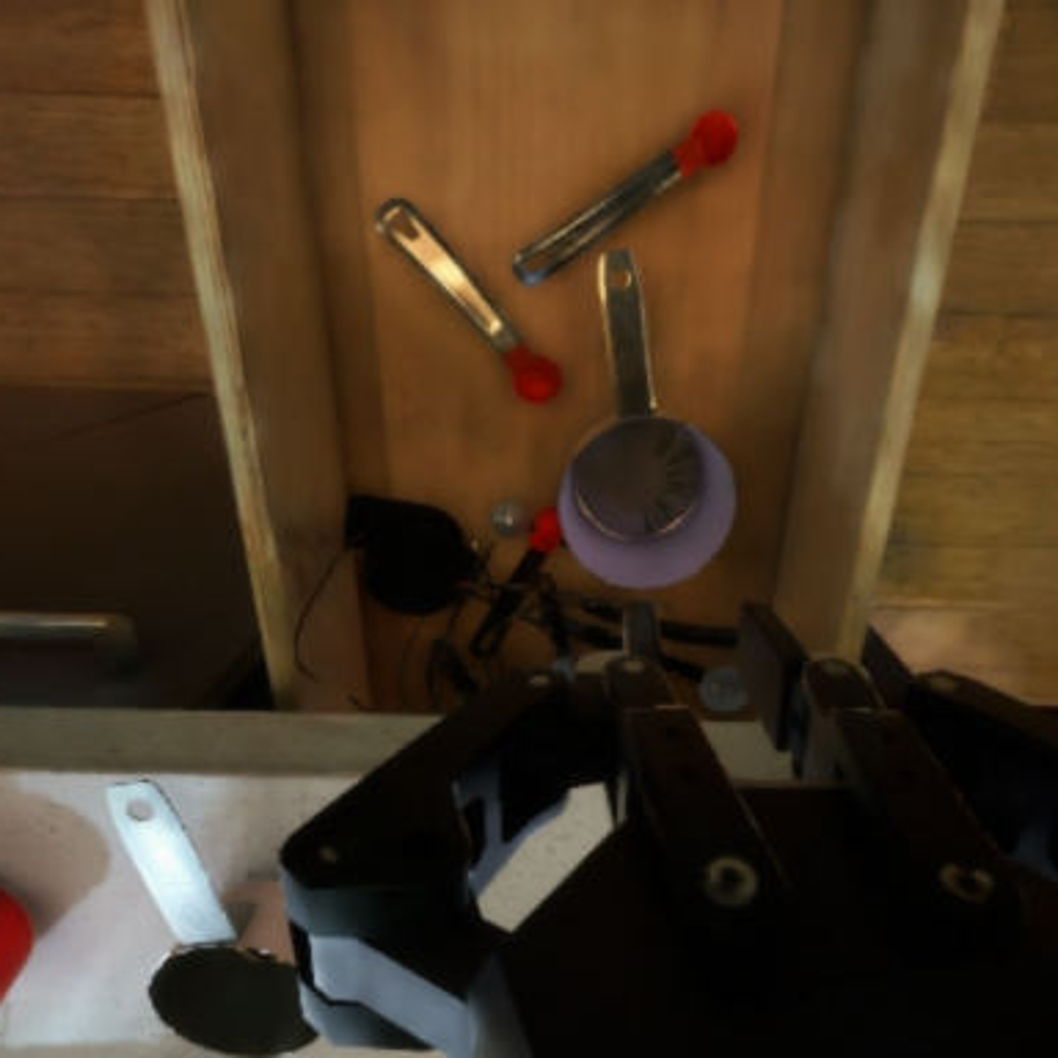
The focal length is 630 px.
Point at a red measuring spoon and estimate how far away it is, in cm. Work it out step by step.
Position in the image: (648, 180)
Edges: (521, 281), (735, 122)
Apparent span = sqrt((735 - 521)**2 + (281 - 122)**2) = 267 px
Actual span ~ 11.5 cm
Distance = focal length * actual span / apparent span = 630 * 11.5 / 267 = 27.1 cm
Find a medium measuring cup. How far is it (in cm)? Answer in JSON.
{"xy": [232, 951], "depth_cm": 24.8}
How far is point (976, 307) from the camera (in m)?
1.03
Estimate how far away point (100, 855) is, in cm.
23.4
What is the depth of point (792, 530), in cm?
33.9
